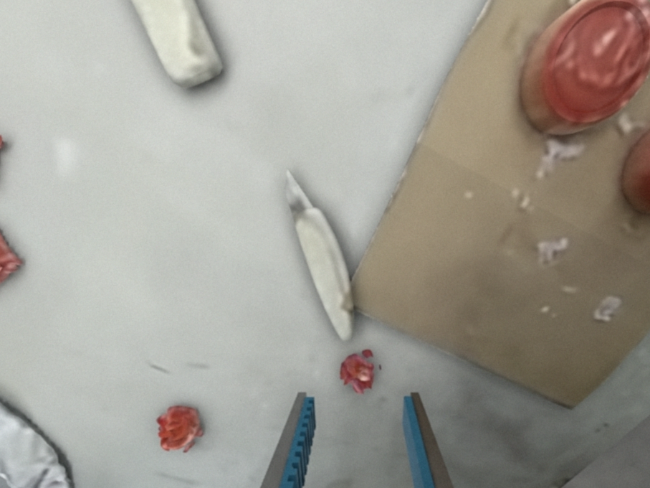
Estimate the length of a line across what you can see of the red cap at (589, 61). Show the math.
True size ~ 3.9 cm
Edge pixels: (551, 23), (629, 101)
Apparent size = sqrt((629 - 551)**2 + (101 - 23)**2) = 110 px
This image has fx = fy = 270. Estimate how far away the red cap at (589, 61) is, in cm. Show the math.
Distance from the camera = focal length * true size / apparent size = 270 * 3.9 / 110 = 9.6 cm
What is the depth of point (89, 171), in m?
0.12
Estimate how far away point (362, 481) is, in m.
0.17
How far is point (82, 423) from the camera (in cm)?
16.1
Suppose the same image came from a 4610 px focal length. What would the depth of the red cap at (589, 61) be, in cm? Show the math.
Distance from the camera = focal length * true size / apparent size = 4610 * 3.9 / 110 = 163.4 cm
